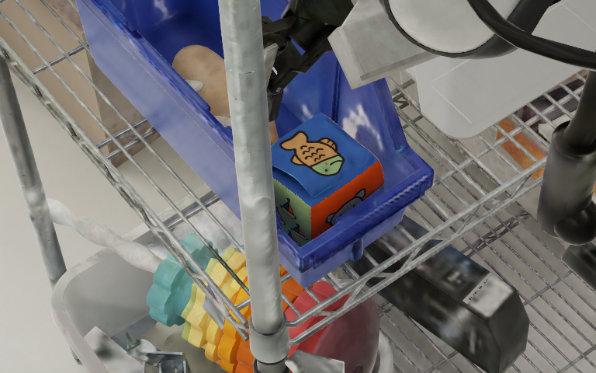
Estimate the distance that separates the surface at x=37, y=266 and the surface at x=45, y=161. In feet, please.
Approx. 0.7 feet
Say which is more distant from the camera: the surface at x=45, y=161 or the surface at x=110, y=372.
The surface at x=45, y=161
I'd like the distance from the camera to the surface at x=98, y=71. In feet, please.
Approx. 6.5 feet
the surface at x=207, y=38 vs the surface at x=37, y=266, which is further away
The surface at x=37, y=266
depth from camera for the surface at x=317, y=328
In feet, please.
Approx. 3.8 feet
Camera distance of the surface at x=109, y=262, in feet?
Approx. 5.6 feet
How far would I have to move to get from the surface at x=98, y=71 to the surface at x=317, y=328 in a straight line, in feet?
Approx. 3.0 feet
